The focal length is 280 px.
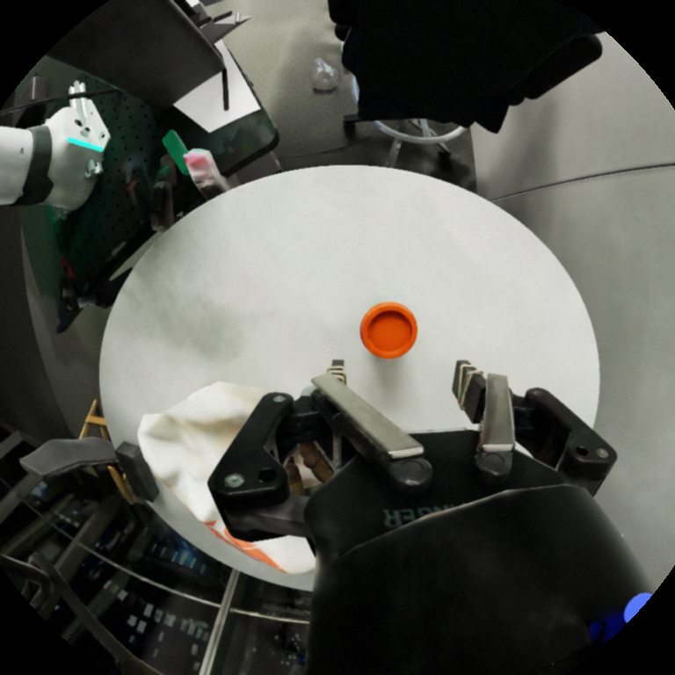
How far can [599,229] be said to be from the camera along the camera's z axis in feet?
1.504

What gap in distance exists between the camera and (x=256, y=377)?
1.063 feet

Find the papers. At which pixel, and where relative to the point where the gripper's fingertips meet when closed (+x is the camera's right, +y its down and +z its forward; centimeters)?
(203, 111), offset (-22.0, -32.8, 9.3)

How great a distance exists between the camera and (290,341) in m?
0.307

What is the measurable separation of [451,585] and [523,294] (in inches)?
13.02

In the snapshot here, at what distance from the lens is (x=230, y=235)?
273 millimetres

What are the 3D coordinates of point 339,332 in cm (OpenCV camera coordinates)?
(0.2, -0.5, 30.1)

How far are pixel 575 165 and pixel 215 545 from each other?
4.426ft

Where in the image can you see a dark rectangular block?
(131, 452)

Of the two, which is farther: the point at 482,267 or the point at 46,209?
the point at 46,209

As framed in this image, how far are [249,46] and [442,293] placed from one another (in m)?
1.854

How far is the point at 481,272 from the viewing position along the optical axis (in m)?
0.270

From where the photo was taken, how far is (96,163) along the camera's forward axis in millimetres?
262

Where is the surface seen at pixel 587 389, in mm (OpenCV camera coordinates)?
(387, 81, 308)

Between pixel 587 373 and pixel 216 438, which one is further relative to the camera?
pixel 587 373

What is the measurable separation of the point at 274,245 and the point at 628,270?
0.751 meters

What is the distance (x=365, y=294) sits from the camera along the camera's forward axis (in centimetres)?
28.6

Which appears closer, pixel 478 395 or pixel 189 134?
pixel 478 395

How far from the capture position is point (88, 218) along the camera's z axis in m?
0.300

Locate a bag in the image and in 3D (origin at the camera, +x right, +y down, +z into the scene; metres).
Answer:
[329, 76], at (-0.041, -1.291, 0.965)
